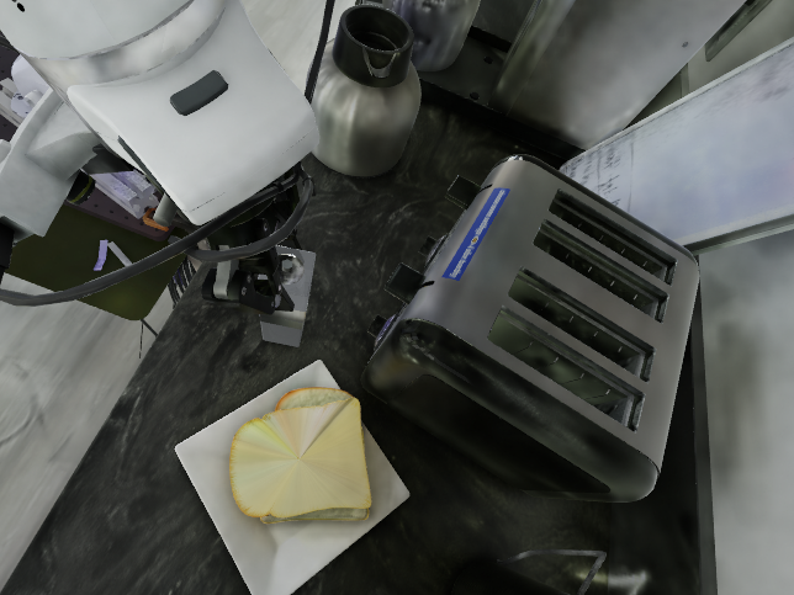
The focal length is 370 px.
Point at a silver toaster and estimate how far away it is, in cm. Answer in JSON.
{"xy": [587, 312], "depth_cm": 33.0}
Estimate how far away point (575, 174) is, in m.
0.625
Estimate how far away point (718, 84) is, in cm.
48.6
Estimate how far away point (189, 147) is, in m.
0.133
